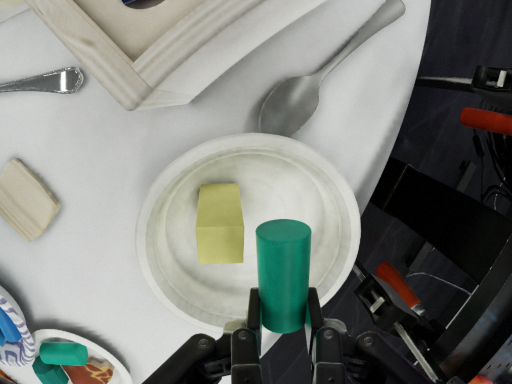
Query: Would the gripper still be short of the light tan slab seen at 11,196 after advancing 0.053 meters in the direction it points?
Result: no
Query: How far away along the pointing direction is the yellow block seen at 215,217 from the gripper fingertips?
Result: 0.024 meters
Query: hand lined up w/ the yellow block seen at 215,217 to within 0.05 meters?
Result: no
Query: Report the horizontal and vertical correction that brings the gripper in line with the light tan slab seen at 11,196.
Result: 0.242 meters to the left; 0.061 meters up
